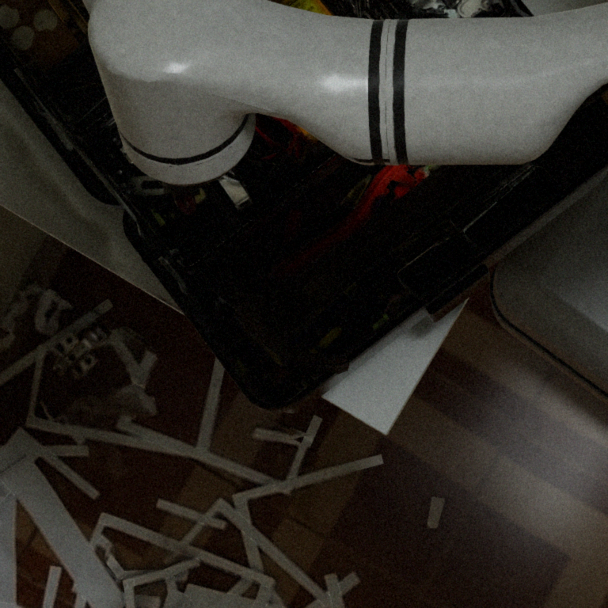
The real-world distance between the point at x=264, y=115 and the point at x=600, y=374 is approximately 2.2 ft.
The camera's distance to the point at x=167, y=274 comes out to 4.9 ft.
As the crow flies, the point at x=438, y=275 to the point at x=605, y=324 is 1.9 ft.
